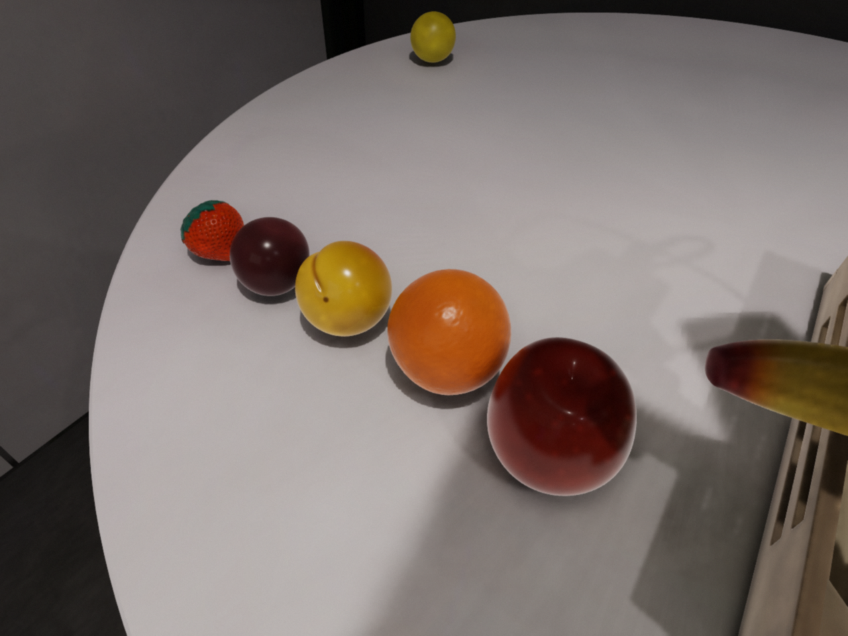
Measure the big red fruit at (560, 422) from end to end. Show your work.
Physical size ~ 7.7 cm
Opposite edges: (538, 491), (587, 343)
Size in pixels = sqrt((587 - 538)**2 + (491 - 343)**2) = 156 px
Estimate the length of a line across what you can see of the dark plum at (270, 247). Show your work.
Physical size ~ 5.2 cm
Opposite edges: (251, 290), (284, 219)
Size in pixels = sqrt((284 - 251)**2 + (290 - 219)**2) = 78 px
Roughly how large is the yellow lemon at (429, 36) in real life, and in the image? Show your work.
Physical size ~ 5.2 cm
Opposite edges: (410, 36), (455, 36)
Size in pixels = 455 - 410 = 45 px
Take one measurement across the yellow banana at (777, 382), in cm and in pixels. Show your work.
Physical size ~ 2.8 cm
Opposite edges: (774, 412), (783, 339)
Size in pixels = sqrt((783 - 774)**2 + (412 - 339)**2) = 74 px
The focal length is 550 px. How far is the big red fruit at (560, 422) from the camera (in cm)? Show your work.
Distance from the camera = focal length * physical size / size in pixels = 550 * 7.7 / 156 = 27.1 cm
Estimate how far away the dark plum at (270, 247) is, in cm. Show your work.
Distance from the camera = focal length * physical size / size in pixels = 550 * 5.2 / 78 = 36.7 cm
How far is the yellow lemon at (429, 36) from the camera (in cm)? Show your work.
Distance from the camera = focal length * physical size / size in pixels = 550 * 5.2 / 45 = 63.6 cm
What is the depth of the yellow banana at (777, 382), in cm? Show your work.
Distance from the camera = focal length * physical size / size in pixels = 550 * 2.8 / 74 = 20.8 cm
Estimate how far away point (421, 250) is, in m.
0.425
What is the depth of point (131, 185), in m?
1.028
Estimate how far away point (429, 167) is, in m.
0.505
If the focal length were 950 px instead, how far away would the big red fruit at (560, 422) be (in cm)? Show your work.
Distance from the camera = focal length * physical size / size in pixels = 950 * 7.7 / 156 = 46.9 cm
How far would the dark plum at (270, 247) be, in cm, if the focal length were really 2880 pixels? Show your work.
Distance from the camera = focal length * physical size / size in pixels = 2880 * 5.2 / 78 = 192.0 cm
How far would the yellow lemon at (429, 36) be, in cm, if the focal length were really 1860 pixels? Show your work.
Distance from the camera = focal length * physical size / size in pixels = 1860 * 5.2 / 45 = 214.9 cm
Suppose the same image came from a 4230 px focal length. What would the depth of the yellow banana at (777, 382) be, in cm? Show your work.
Distance from the camera = focal length * physical size / size in pixels = 4230 * 2.8 / 74 = 160.1 cm
